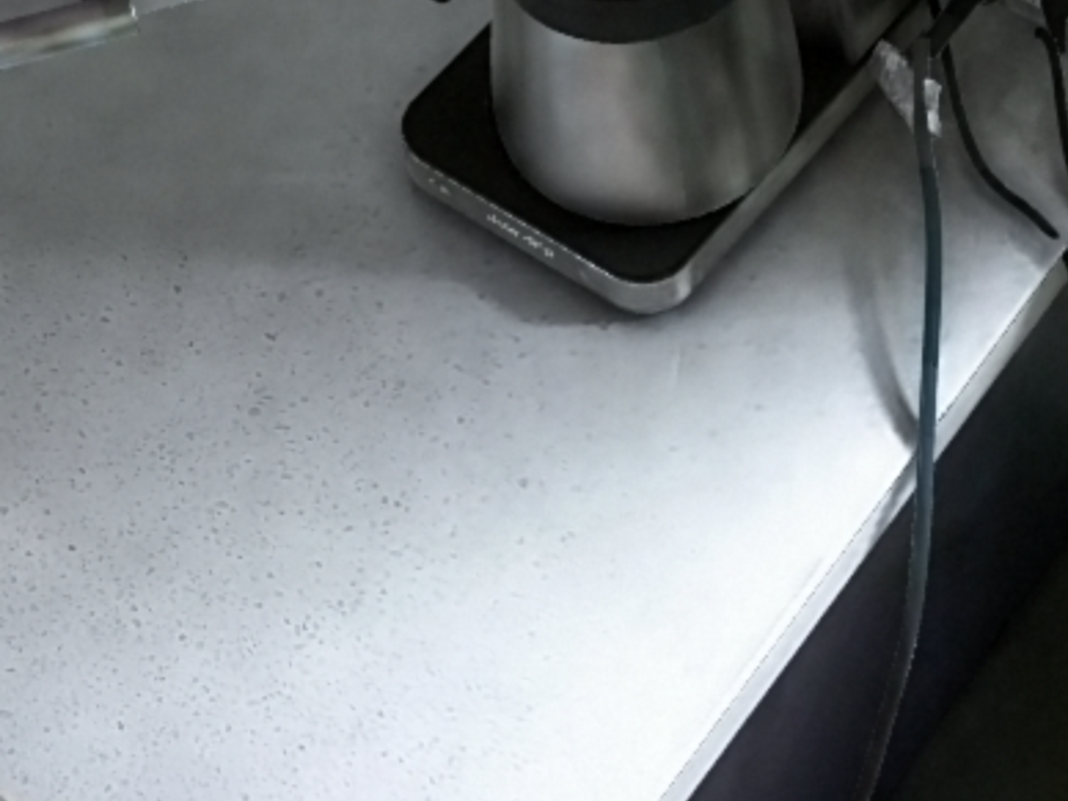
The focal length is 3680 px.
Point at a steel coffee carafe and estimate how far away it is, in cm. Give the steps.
Position in the image: (590, 78)
Opposite edges: (493, 87), (795, 33)
Apparent size = √((795 − 493)² + (87 − 33)²) = 307 px
True size ≈ 14.9 cm
Distance from the camera = focal length × true size ÷ apparent size = 3680 × 14.9 ÷ 307 = 178.6 cm
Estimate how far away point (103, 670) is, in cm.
170.7
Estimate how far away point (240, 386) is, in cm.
180.0
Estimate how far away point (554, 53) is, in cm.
172.7
